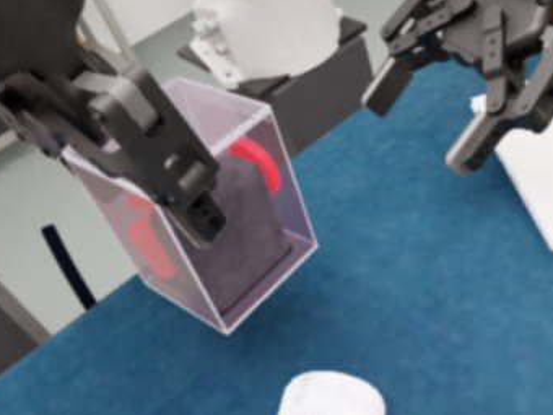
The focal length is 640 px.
Is pixel (524, 148) less than 0.7 m away from where the picture was taken? (yes/no)
yes
Estimate the camera's range to pixel (238, 26). Answer in a sentence.
The distance between the camera and pixel (238, 26) comes out to 0.743 m.
Estimate the camera's range to pixel (428, 21). Answer in a sentence.
The depth of pixel (428, 21) is 0.417 m.
Of the two, pixel (309, 17) and pixel (38, 103), which is closest to the camera? Answer in a sentence.
Checking pixel (309, 17) against pixel (38, 103), the one with less depth is pixel (38, 103).
From the camera's point of view, is pixel (275, 41) or pixel (129, 127) farther away? Answer in a sentence.
For pixel (129, 127) versus pixel (275, 41), the deeper object is pixel (275, 41).
